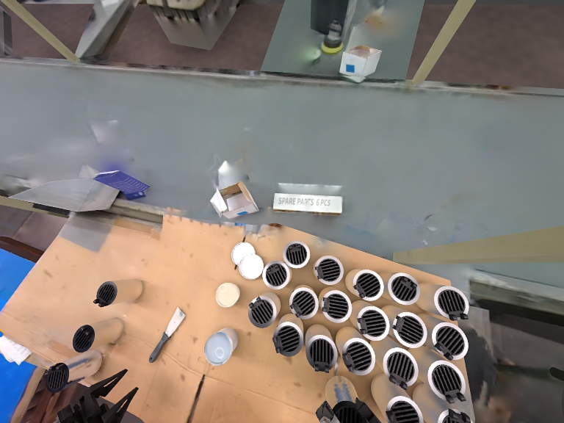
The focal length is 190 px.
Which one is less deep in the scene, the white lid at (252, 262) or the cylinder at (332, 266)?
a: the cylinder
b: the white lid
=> a: the cylinder
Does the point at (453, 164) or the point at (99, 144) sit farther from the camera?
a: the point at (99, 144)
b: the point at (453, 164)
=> a: the point at (99, 144)
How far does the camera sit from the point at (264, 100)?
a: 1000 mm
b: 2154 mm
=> a: 1000 mm
